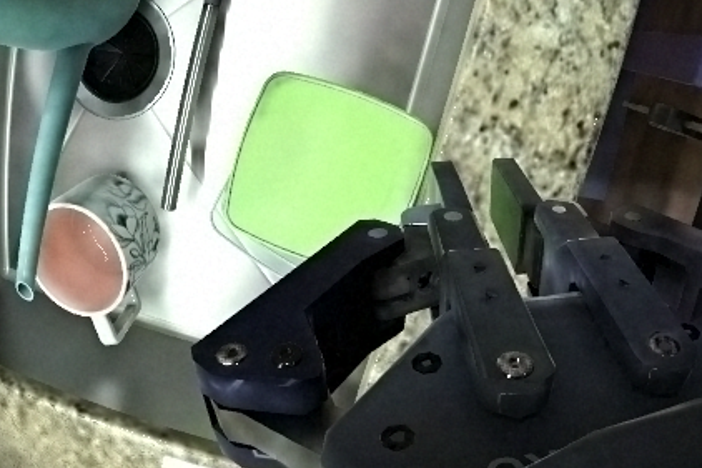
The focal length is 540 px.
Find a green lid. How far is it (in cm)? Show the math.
Location: (328, 135)
Opposite edges: (237, 143), (413, 202)
Apparent size = √((413 - 237)² + (202 - 143)²) = 186 px
Real size ≈ 11.1 cm
Depth = focal length × real size / apparent size = 540 × 11.1 / 186 = 32.2 cm
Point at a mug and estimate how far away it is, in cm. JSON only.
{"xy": [79, 257], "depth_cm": 45.7}
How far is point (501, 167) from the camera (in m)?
0.160
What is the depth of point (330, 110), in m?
0.307
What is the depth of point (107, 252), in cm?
47.8
